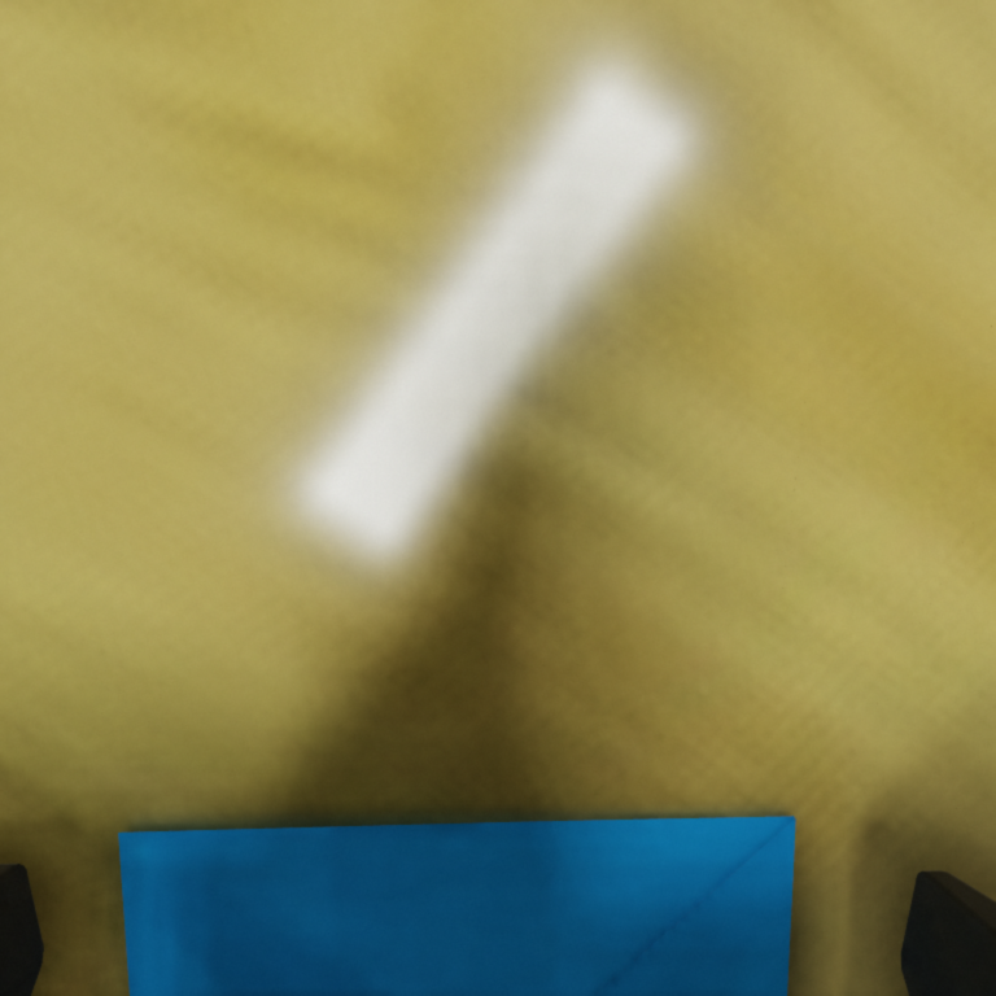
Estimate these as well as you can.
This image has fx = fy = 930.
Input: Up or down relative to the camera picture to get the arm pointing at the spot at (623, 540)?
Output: Up, as the camera sees it.
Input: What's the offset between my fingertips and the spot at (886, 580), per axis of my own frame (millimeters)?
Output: Approximately 50 mm right, 31 mm up and 21 mm forward.
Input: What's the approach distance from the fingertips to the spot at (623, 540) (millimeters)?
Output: About 22 mm, forward only.
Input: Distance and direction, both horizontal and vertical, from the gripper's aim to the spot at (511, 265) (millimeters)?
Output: That's 4 mm right and 68 mm up.
